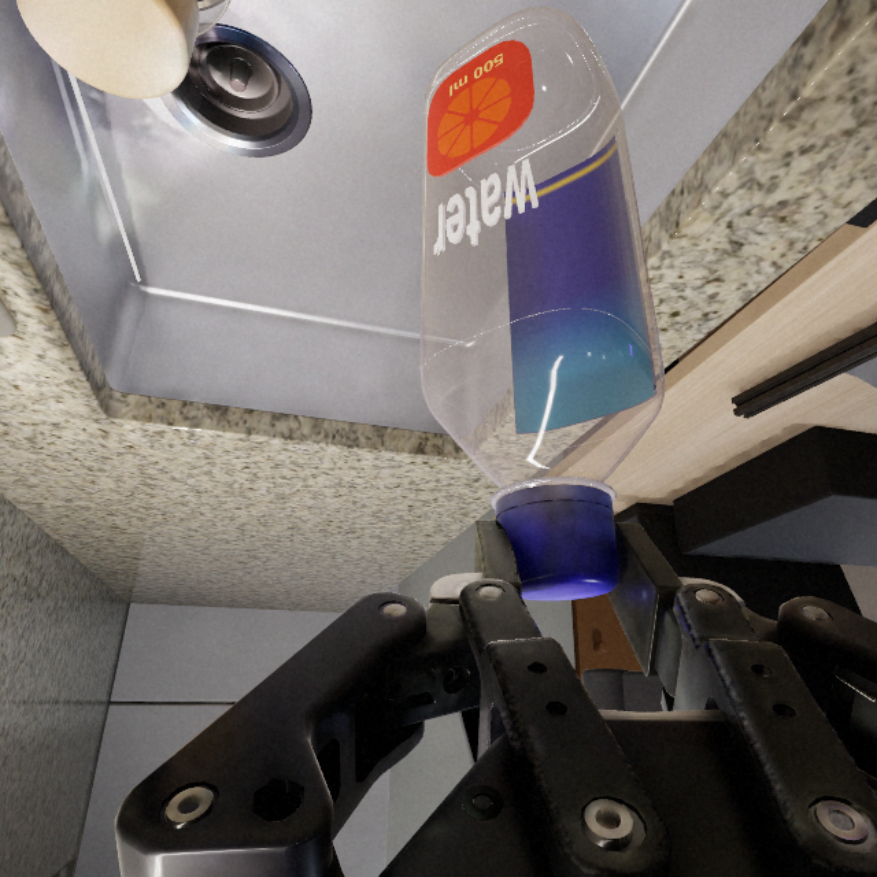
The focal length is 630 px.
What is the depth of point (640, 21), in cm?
43.1
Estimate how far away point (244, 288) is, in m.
0.708
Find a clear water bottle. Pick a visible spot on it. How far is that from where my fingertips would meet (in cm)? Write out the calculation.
Where the fingertips would meet: at (552, 555), depth ~ 16.9 cm
Clear water bottle: at (548, 376), depth ~ 15.1 cm
Ahead = object depth - fingertip depth = 15.1 - 16.9 = -1.8 cm
Right of the fingertips ~ -0.3 cm
Down from the fingertips ~ -4.6 cm
Distance = sqrt(ahead**2 + right**2 + down**2) = sqrt((-1.8)**2 + (-0.3)**2 + (-4.6)**2) = 4.9 cm
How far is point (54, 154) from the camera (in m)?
0.464
